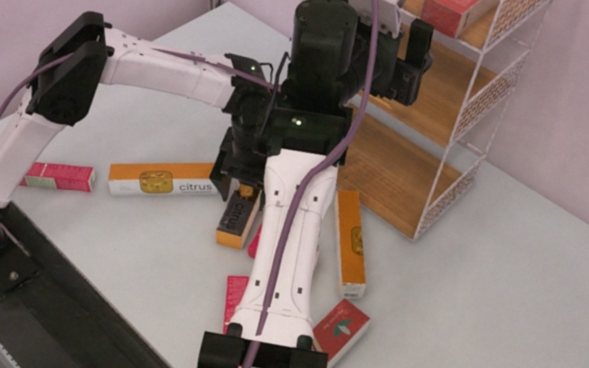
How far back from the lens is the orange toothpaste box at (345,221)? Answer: Approx. 42.8 inches
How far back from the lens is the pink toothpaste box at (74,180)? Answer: Approx. 44.2 inches
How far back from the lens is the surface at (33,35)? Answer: Approx. 49.3 inches
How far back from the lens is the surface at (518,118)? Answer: Approx. 45.8 inches
